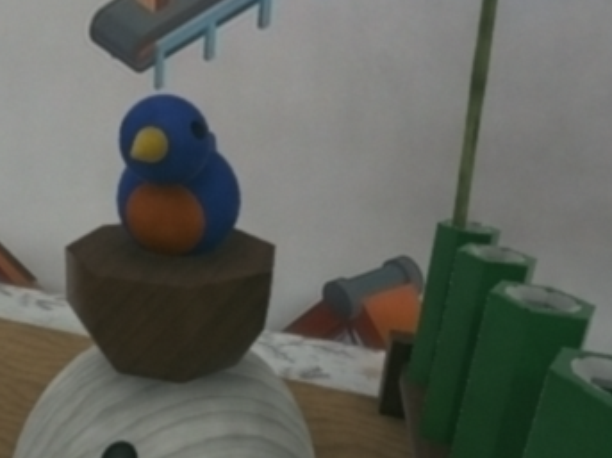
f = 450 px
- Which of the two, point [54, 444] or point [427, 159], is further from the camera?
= point [427, 159]
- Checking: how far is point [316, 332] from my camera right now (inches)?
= 13.2
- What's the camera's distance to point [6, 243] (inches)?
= 13.1
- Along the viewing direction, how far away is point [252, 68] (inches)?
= 11.6
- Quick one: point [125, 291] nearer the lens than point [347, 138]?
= Yes.
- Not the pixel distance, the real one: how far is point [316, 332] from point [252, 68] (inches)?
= 7.4
